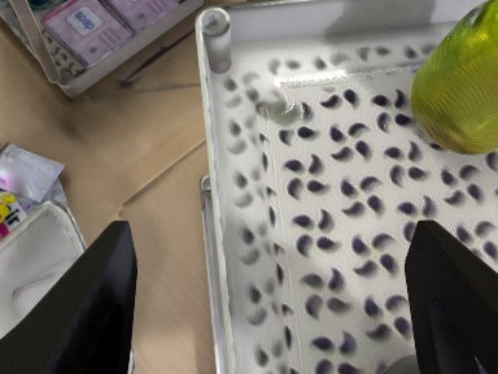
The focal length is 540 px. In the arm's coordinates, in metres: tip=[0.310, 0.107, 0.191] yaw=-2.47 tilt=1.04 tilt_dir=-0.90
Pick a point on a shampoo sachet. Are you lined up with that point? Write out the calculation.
Shampoo sachet: at (30, 174)
Spot straight below the gripper: (251, 298)
Error right in the image ≈ -0.179 m
Error up in the image ≈ 0.120 m
Image right, in the arm's axes = (cos(yaw), sin(yaw)) = (cos(-2.47), sin(-2.47)) = (-0.783, -0.622)
Image up, in the arm's axes = (-sin(yaw), cos(yaw)) = (0.622, -0.783)
Move = error right × image right + error up × image up = -0.179 × (-0.783, -0.622) + 0.120 × (0.622, -0.783) = (0.215, 0.017) m
New position = tip + move = (0.310, 0.107) + (0.215, 0.017) = (0.525, 0.124) m
Distance to move = √(0.215² + 0.017²) = 0.216 m
Lined up (within 0.02 m)? 0.216 ≥ 0.02, so no
